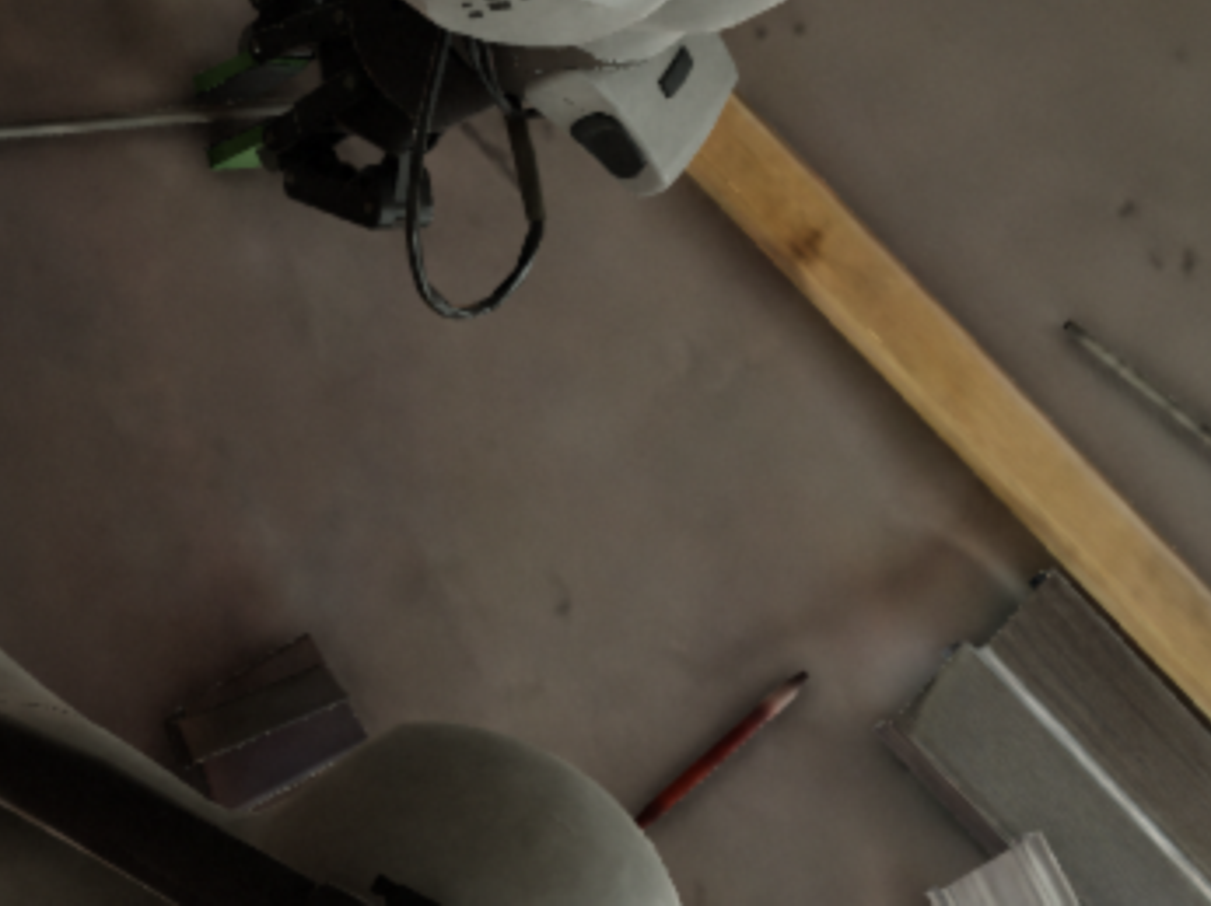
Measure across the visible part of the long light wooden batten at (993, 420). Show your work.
Real size ≈ 3.6 cm
Edges: (957, 454), (1023, 392)
Apparent size = √((1023 - 957)² + (454 - 392)²) = 91 px
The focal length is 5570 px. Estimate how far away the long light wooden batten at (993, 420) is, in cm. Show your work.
Depth = focal length × real size / apparent size = 5570 × 3.6 / 91 = 220.4 cm
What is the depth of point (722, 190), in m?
2.194
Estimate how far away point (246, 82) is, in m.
2.127
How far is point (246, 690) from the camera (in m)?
2.071
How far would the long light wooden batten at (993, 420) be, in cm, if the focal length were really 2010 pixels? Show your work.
Depth = focal length × real size / apparent size = 2010 × 3.6 / 91 = 79.5 cm
